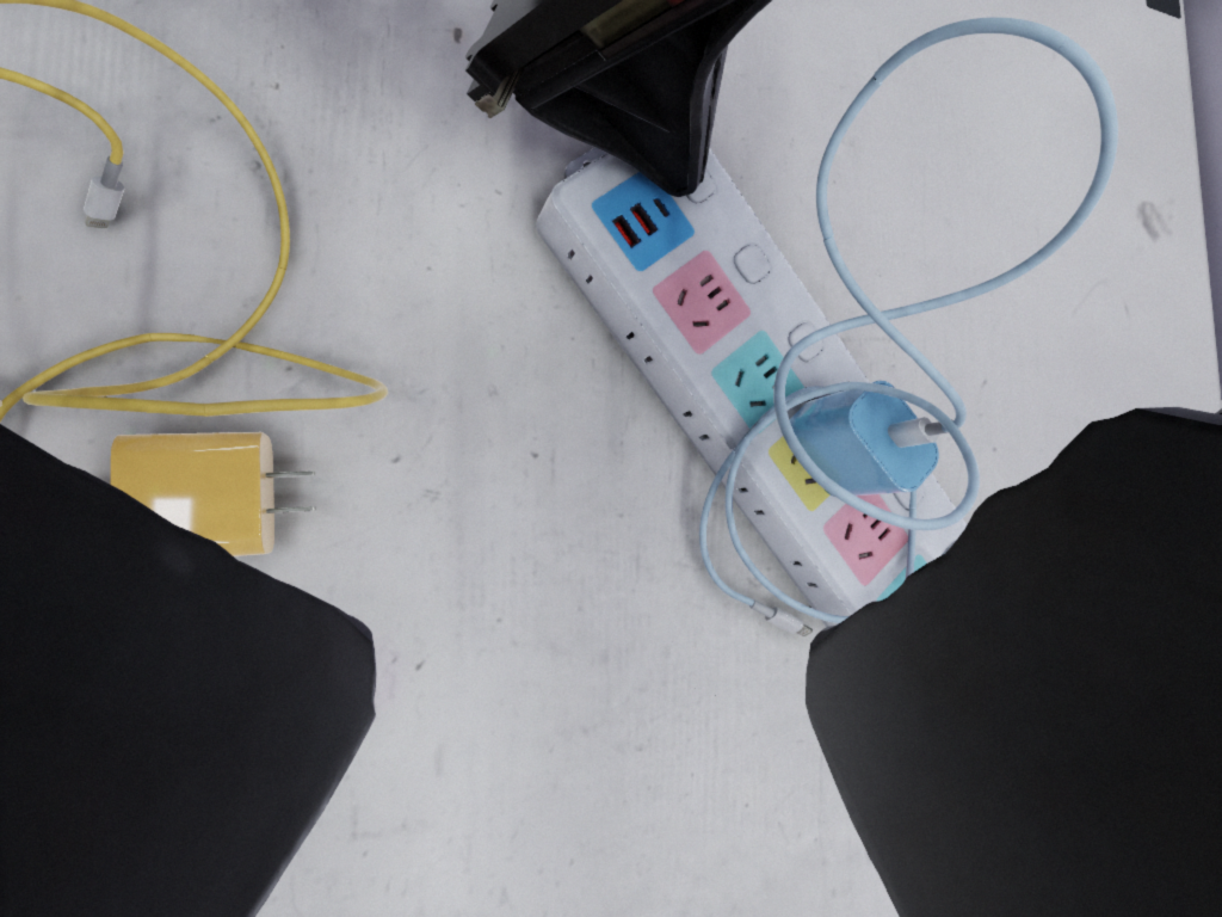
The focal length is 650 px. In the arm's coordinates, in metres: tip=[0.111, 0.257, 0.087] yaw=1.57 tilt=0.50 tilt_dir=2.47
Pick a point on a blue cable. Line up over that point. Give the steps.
Blue cable: pixel (776, 617)
Spot straight below the gripper: (460, 557)
Gap right in the image: about 0.142 m
Gap up in the image: about -0.029 m
Image right, in the arm's axes = (cos(yaw), sin(yaw)) = (cos(1.57), sin(1.57)) = (0.001, 1.000)
Image up, in the arm's axes = (-sin(yaw), cos(yaw)) = (-1.000, 0.001)
Move = gap right * image right + gap up * image up = 0.142 * (0.001, 1.000) + (-0.029) * (-1.000, 0.001) = (0.029, 0.142) m
New position = tip + move = (0.111, 0.257) + (0.029, 0.142) = (0.140, 0.399) m
Distance to move = sqrt(0.029^2 + 0.142^2) = 0.145 m
Lined up before moving (within 0.02 m)? 0.145 >= 0.02, so no
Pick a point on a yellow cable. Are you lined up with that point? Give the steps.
Yellow cable: pixel (79, 400)
Spot straight below the gripper: (460, 557)
Gap right in the image: about -0.097 m
Gap up in the image: about 0.041 m
Image right, in the arm's axes = (cos(yaw), sin(yaw)) = (cos(1.57), sin(1.57)) = (0.001, 1.000)
Image up, in the arm's axes = (-sin(yaw), cos(yaw)) = (-1.000, 0.001)
Move = gap right * image right + gap up * image up = -0.097 * (0.001, 1.000) + 0.041 * (-1.000, 0.001) = (-0.041, -0.097) m
New position = tip + move = (0.111, 0.257) + (-0.041, -0.097) = (0.070, 0.160) m
Distance to move = sqrt((-0.041)^2 + (-0.097)^2) = 0.105 m
Lined up (within 0.02 m)? 0.105 >= 0.02, so no
